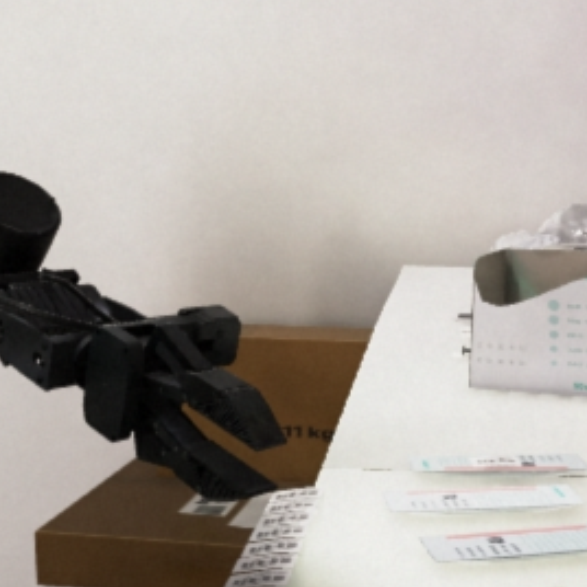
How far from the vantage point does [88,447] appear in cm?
210.7

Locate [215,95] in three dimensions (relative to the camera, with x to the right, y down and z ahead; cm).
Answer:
(-13.7, -36.0, 197.5)

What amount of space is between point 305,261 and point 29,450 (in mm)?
656

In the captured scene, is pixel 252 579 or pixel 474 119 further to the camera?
pixel 474 119

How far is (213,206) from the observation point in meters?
2.005

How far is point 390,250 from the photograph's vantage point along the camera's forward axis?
1.968 m

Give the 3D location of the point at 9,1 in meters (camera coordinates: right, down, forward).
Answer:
(-0.502, -0.524, 2.006)

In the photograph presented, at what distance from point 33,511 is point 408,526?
1644mm

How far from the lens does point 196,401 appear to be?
732 millimetres

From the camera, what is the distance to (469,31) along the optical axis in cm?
189.2

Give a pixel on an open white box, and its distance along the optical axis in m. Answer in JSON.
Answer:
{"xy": [574, 316], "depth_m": 0.931}

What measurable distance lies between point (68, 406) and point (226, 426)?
144.3cm

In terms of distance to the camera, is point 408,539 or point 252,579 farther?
point 408,539

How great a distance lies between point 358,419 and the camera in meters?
0.874

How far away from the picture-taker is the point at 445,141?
6.316ft

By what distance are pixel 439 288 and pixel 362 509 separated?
1035 millimetres

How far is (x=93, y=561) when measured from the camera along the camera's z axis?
1.669 meters
